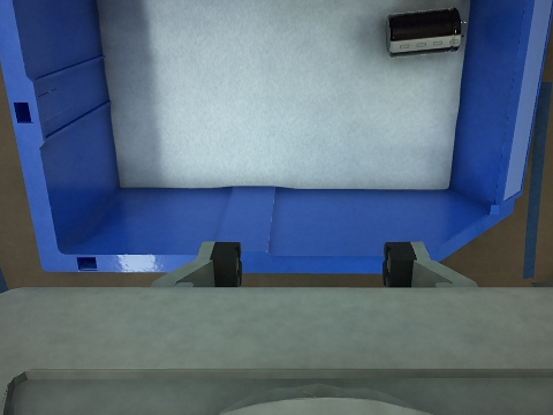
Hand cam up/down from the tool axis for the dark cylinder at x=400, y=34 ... Up
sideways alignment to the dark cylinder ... 6.0 centimeters right
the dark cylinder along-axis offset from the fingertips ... 18.7 centimeters
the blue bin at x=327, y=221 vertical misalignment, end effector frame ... 5.9 centimeters down
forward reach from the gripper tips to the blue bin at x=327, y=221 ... 15.4 centimeters
